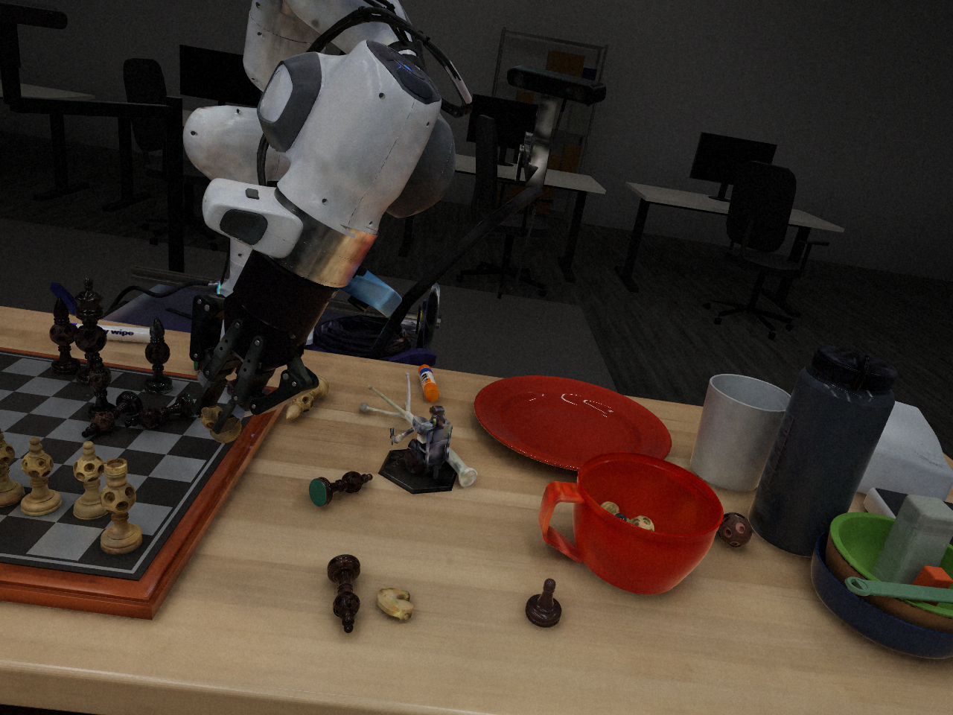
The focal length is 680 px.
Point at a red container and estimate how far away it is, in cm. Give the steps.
Location: (687, 535)
Edges: (577, 480), (700, 560)
Size in the image = sqrt((700 - 577)^2 + (560 - 480)^2) = 147 px
Actual size ≈ 12.8 cm
Distance = focal length * actual size / size in the image = 680 * 12.8 / 147 = 59.2 cm
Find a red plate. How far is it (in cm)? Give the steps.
Location: (562, 427)
Edges: (474, 400), (670, 449)
Size in the image = sqrt((670 - 474)^2 + (449 - 400)^2) = 202 px
Actual size ≈ 25.6 cm
Distance = focal length * actual size / size in the image = 680 * 25.6 / 202 = 86.2 cm
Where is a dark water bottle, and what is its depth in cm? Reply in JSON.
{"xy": [824, 453], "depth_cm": 66.8}
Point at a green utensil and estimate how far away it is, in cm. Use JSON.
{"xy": [914, 590], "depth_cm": 57.9}
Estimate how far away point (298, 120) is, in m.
0.526
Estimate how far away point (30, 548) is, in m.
0.529
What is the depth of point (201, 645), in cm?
49.6
